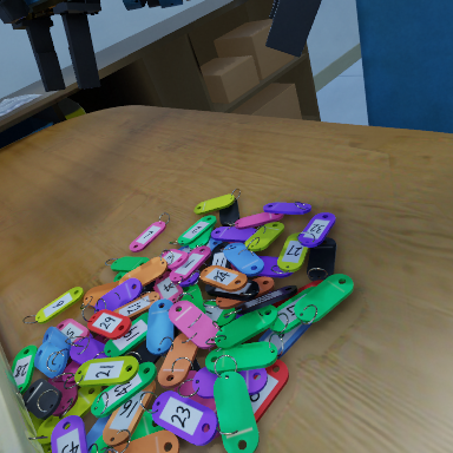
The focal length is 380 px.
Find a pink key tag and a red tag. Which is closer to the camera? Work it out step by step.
Pink key tag: pixel (142, 241), depth ≈ 41.3 cm
Red tag: pixel (257, 401), depth ≈ 23.4 cm
Depths: 23.4 < 41.3
Answer: red tag
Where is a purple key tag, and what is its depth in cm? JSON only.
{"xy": [123, 289], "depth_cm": 34.3}
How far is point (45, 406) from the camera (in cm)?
27.1
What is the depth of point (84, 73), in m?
0.401
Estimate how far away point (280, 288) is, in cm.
29.7
